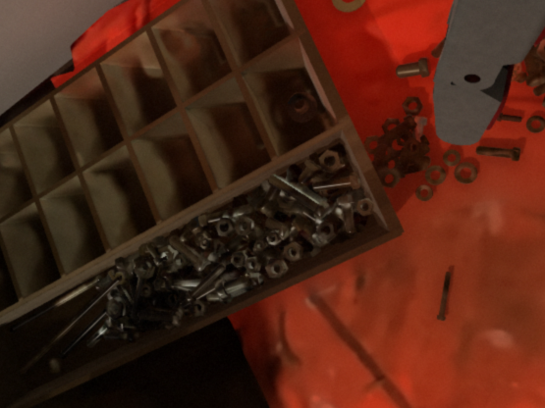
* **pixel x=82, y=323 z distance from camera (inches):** 17.5
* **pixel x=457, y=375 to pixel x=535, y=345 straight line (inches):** 1.8
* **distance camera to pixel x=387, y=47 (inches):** 14.9
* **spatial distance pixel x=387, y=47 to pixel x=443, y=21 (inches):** 1.4
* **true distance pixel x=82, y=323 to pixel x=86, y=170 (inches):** 4.9
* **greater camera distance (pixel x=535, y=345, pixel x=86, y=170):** pixel x=86, y=170
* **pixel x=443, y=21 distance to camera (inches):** 14.5
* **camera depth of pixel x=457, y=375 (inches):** 14.0
